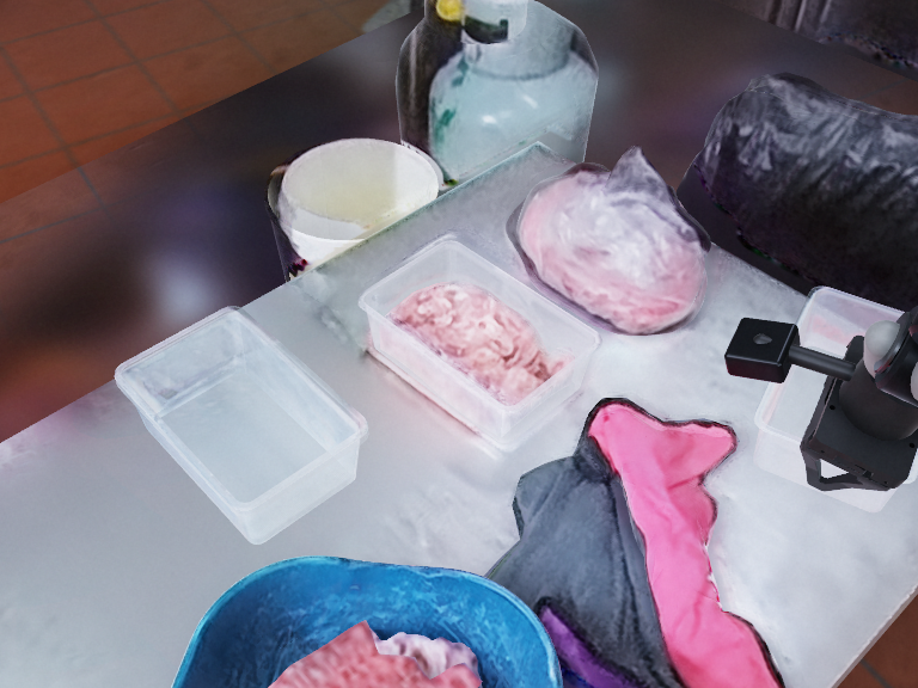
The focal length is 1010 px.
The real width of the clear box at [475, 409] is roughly 12.9 centimeters.
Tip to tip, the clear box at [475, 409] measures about 19.4 centimeters.
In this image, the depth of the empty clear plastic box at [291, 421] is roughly 87.1 centimeters.
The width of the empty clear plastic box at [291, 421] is 13.0 centimeters.
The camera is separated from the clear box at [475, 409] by 85.4 centimeters.
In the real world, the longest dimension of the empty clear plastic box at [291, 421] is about 19.5 centimeters.
